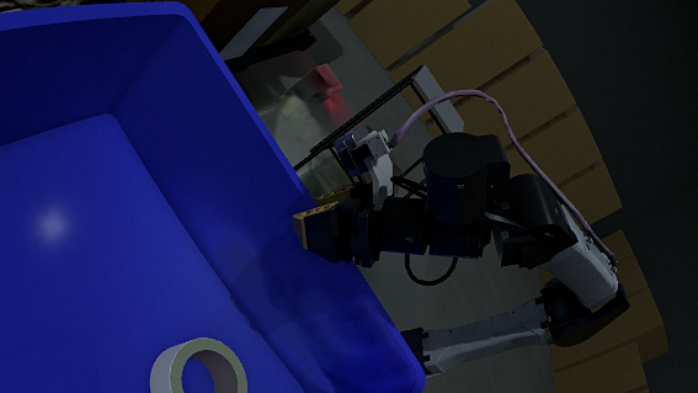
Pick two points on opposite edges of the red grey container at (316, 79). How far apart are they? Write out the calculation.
Real span ≈ 38.5 cm
Edges: (281, 113), (333, 73)
Span in the image = √((333 − 281)² + (113 − 73)²) = 66 px
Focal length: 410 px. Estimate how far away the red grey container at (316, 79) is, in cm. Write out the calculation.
Depth = focal length × real span ÷ span in the image = 410 × 38.5 ÷ 66 = 239.2 cm
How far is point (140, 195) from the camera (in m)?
0.53
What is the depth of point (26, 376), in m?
0.31
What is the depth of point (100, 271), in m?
0.43
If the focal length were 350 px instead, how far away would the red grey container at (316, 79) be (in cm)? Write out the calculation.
Depth = focal length × real span ÷ span in the image = 350 × 38.5 ÷ 66 = 204.2 cm
